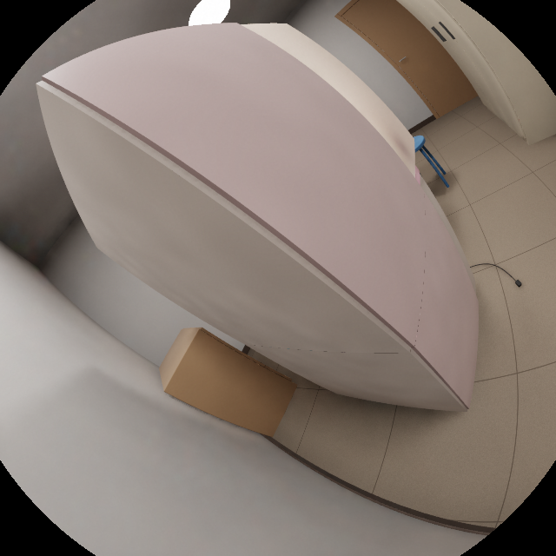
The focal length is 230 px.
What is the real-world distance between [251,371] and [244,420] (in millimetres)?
360

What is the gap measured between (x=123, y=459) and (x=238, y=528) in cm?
28.1

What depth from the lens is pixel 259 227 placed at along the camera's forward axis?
10.03 inches

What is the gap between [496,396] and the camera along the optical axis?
52.2 centimetres

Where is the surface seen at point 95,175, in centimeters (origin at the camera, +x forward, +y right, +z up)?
(27.2, -30.8, 17.4)

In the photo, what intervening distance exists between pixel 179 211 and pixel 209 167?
0.267 feet

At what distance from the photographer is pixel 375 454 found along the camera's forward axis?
0.794 metres

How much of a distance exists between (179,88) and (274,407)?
5.675 feet

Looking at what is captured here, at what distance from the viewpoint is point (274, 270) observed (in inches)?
12.28

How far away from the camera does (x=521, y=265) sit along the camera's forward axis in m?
0.677

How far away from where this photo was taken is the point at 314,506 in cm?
46.0

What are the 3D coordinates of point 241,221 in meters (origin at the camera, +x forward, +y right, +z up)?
(0.245, -0.040, 0.063)

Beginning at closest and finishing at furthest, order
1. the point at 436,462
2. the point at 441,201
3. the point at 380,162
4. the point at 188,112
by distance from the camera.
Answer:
the point at 188,112 → the point at 380,162 → the point at 436,462 → the point at 441,201

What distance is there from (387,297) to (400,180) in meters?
0.362

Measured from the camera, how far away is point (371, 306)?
0.319 metres

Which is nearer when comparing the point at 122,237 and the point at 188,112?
the point at 188,112

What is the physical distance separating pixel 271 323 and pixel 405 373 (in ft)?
1.208

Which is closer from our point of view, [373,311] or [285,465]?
[373,311]

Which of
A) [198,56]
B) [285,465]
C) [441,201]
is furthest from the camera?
[441,201]

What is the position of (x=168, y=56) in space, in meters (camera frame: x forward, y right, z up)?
(0.224, -0.184, 0.376)

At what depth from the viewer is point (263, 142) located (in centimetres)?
27.9

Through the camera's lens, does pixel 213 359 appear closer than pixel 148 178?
No

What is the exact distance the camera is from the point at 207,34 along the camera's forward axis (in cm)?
28.2
